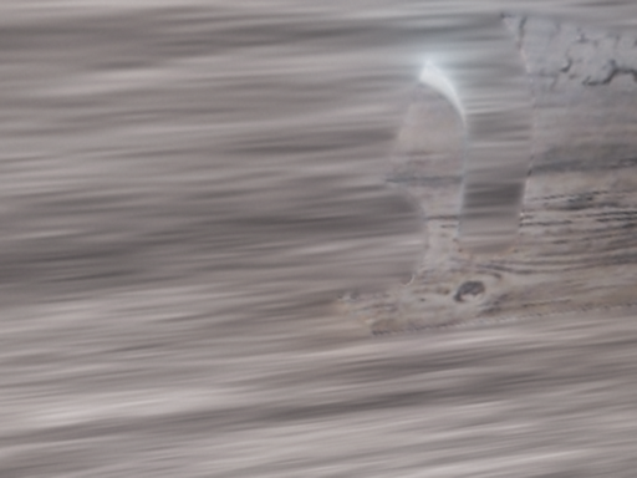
Which has the larger distance to the camera, pixel (95, 102) or pixel (266, 382)? Answer: pixel (266, 382)
Of pixel (610, 217) and pixel (154, 158), which has the smaller depth? Answer: pixel (154, 158)
what depth is pixel (83, 156) at
Give it in centimetres. Digits only. Answer: 18.0
How far from the camera would you say pixel (261, 147) is? Give it in centimetres. Digits only. Answer: 18.7
I'd like the distance from the camera to pixel (112, 407). Give it in centimetres. Digits only. Answer: 23.4
